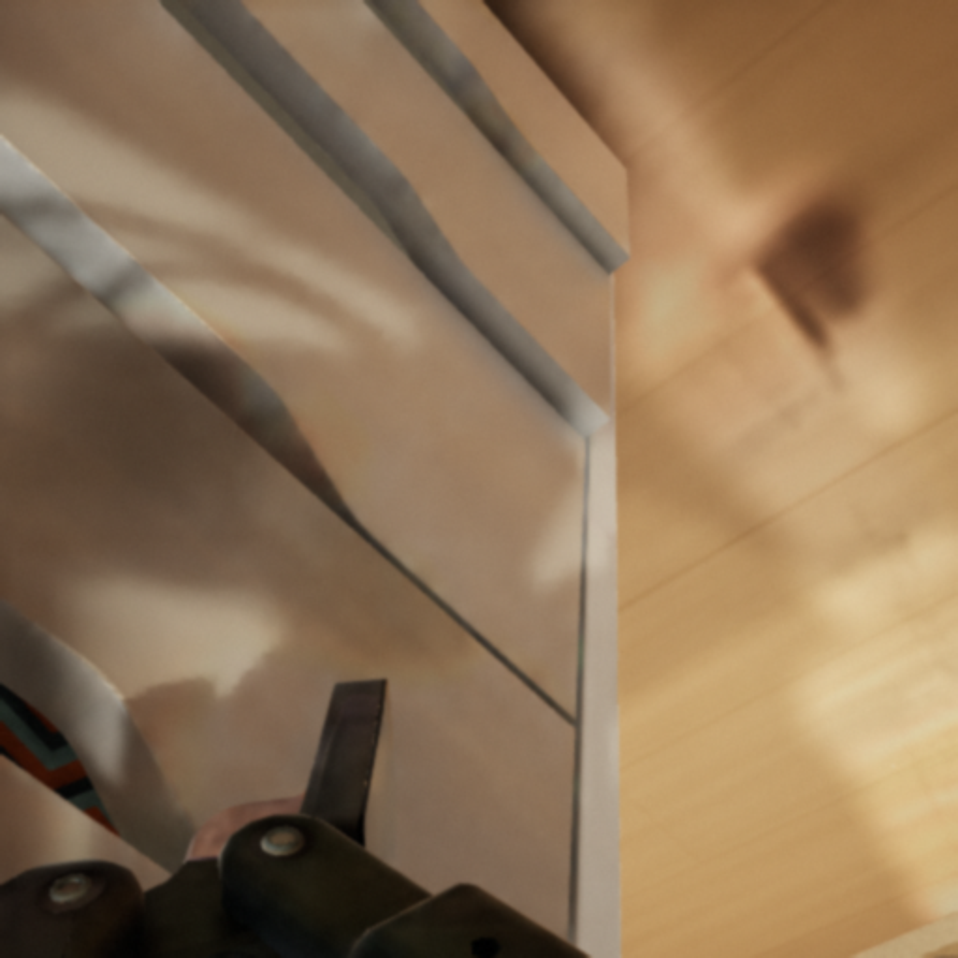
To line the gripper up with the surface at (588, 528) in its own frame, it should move 0.008 metres to the right and 0.035 metres down.
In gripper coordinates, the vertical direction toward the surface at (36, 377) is up.
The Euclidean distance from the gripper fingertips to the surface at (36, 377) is 0.136 metres.
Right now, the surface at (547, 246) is 0.354 metres from the gripper tips.
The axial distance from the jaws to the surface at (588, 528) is 0.211 metres.
